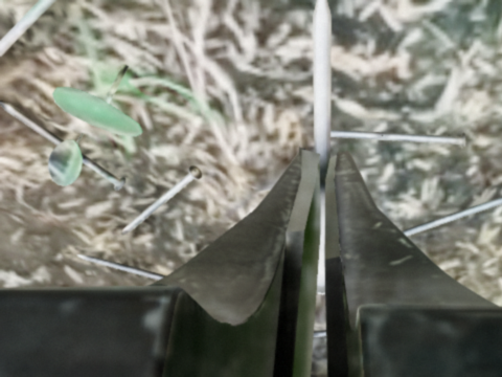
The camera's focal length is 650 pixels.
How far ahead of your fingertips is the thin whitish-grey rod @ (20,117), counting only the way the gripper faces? 2.1 cm from the fingertips.
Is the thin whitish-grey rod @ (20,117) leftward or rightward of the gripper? It's left for the thin whitish-grey rod @ (20,117).
